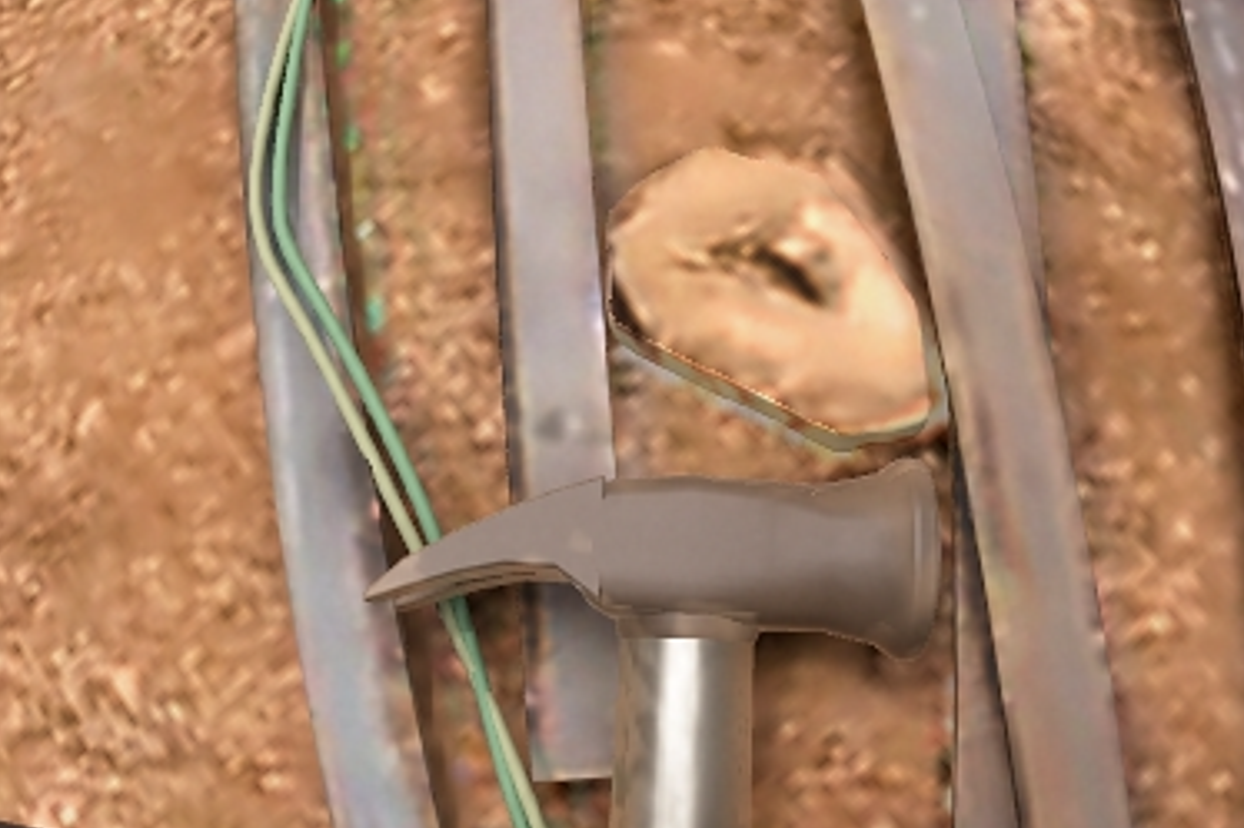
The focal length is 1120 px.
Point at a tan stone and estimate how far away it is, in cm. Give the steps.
Position in the image: (829, 304)
Endpoints: (612, 209), (924, 360)
Apparent size = sqrt((924 - 612)^2 + (360 - 209)^2) = 347 px
True size: about 6.0 cm
Depth = focal length * true size / apparent size = 1120 * 6.0 / 347 = 19.4 cm
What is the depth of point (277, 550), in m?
0.192
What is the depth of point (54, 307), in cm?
20.7
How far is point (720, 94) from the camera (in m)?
0.214
